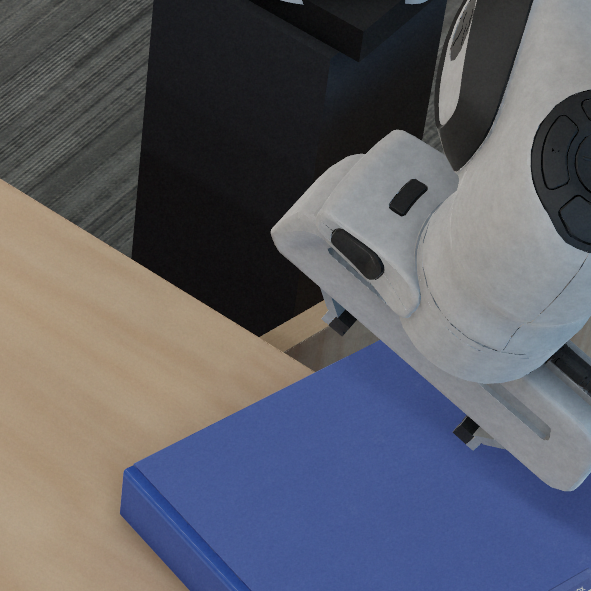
Input: I want to know how far the point at column 541, row 43 is from the camera.
(a) 1.35 meters
(b) 2.74 meters
Output: (a)
Input: I want to know how far the point at column 33, row 5 is from the camera.
(a) 5.70 meters
(b) 3.27 meters
Output: (b)
Input: I want to know how far the point at column 534, row 478 is from the camera.
(a) 1.62 meters
(b) 4.07 meters
(c) 2.57 meters
Output: (a)
Input: I want to know how far the point at column 375, row 579 is from the camera.
(a) 1.56 meters
(b) 0.34 meters
(c) 0.56 meters
(d) 0.94 meters
Output: (a)
Input: I want to know how far the point at column 403, row 115 is from the camera.
(a) 2.06 meters
(b) 0.20 meters
(c) 0.95 meters
(d) 0.43 meters
Output: (a)
Input: I want to know how far the point at column 471, row 318 is from the camera.
(a) 2.74 meters
(b) 1.39 meters
(c) 1.95 meters
(d) 3.85 meters
Output: (b)
